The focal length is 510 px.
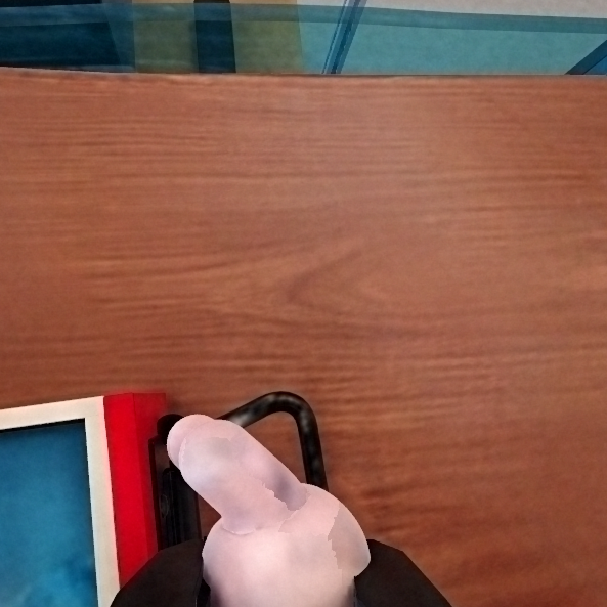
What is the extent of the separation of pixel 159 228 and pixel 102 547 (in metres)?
0.15

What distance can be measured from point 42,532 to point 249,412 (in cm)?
8.0

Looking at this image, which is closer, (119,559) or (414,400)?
(119,559)

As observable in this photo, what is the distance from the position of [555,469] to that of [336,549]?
0.694 ft

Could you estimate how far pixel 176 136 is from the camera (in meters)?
0.26

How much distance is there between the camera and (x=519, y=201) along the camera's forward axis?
0.934 feet

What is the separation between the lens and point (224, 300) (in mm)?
249

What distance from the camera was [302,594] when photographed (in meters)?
0.09

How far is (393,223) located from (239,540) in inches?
8.10

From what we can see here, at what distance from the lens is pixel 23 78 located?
0.25 metres

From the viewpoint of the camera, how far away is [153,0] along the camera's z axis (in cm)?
87.3

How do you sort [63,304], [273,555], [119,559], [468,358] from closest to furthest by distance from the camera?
[273,555]
[119,559]
[63,304]
[468,358]

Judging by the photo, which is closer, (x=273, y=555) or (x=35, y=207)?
(x=273, y=555)

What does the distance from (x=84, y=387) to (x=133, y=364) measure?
0.076 feet

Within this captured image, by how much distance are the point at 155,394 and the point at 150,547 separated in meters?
0.06

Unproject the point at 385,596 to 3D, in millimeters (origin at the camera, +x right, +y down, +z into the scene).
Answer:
(14, 49, 86)

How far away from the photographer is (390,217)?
0.887ft

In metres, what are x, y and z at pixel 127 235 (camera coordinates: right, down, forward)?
(-0.084, -0.032, 0.247)

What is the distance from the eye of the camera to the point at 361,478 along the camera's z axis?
244mm

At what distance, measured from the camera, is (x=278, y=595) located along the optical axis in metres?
0.09

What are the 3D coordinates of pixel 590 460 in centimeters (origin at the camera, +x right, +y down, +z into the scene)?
(14.9, 8.1, 26.4)

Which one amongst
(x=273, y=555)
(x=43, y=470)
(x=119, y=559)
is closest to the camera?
(x=273, y=555)

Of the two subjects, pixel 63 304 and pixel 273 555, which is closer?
pixel 273 555
